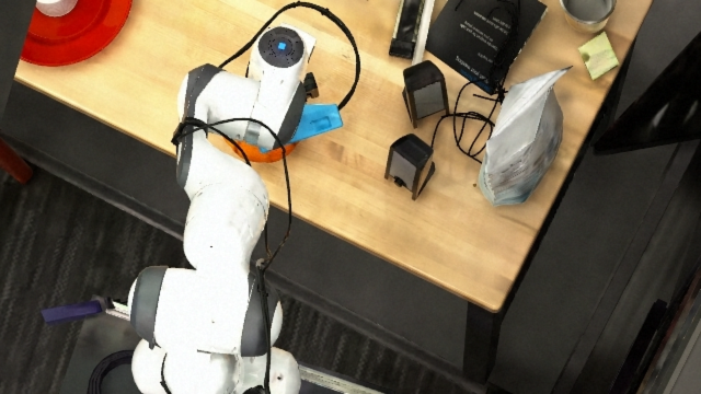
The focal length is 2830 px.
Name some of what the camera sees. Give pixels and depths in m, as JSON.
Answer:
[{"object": "printed card", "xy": [473, 53], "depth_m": 4.630}, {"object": "black speaker", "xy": [427, 97], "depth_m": 4.512}, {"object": "long white strip", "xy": [422, 32], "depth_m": 4.635}, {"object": "yellow sticky note", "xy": [597, 62], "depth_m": 4.624}]

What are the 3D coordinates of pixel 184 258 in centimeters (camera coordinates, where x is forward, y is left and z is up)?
(561.1, 32.9, -12.3)

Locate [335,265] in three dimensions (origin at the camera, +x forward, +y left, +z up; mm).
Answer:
(5604, 29, -135)

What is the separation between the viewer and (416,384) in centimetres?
555.6

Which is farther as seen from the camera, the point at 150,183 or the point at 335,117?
the point at 150,183

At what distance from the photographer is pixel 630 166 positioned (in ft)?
18.482

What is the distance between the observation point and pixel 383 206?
459.5 centimetres

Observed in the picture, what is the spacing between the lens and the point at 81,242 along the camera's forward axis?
5.620 metres

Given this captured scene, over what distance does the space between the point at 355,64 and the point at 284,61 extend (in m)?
0.465

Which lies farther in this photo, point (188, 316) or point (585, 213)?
point (585, 213)

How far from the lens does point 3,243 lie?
5622 mm

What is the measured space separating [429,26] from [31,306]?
1.311 meters

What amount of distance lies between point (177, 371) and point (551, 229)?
1.740 meters

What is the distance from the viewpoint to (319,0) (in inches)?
183.72

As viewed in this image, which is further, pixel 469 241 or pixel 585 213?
pixel 585 213

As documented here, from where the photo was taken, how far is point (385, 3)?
15.296ft

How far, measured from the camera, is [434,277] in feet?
14.994

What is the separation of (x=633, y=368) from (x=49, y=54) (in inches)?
43.76
